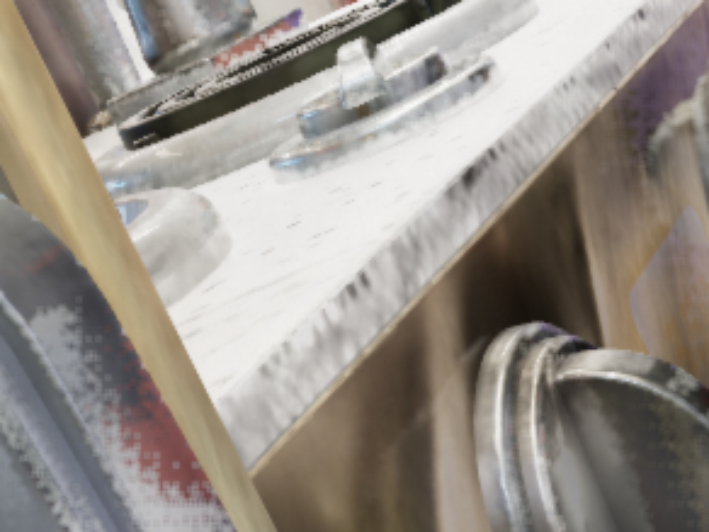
Query: How far from the camera would you say the spot at <681, 64> is, in m? No need to be exact.
Result: 0.41 meters
Query: Distance of the spot at <681, 64> relative to the spot at <481, 248>, in m? No need to be exact.
Result: 0.14 meters
Query: Is the spot at <481, 248> less than 0.4 meters out from the lens? Reply YES or NO.
Result: YES
